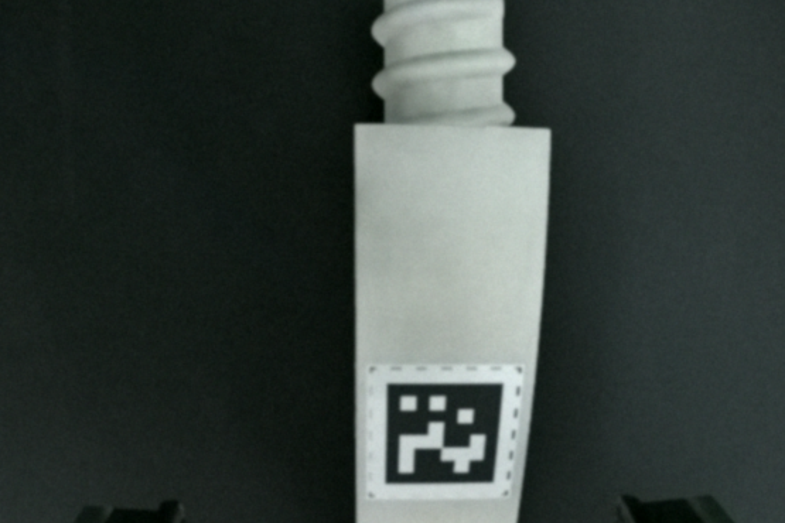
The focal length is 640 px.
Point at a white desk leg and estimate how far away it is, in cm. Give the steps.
Pixel: (437, 512)
Edge pixels: (356, 301), (541, 301)
Apparent span = 541 - 356 = 185 px
Physical span ~ 3.0 cm
Distance = focal length * physical span / apparent span = 640 * 3.0 / 185 = 10.4 cm
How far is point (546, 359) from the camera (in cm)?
13.4
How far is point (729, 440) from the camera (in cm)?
13.9
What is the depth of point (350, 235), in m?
0.127
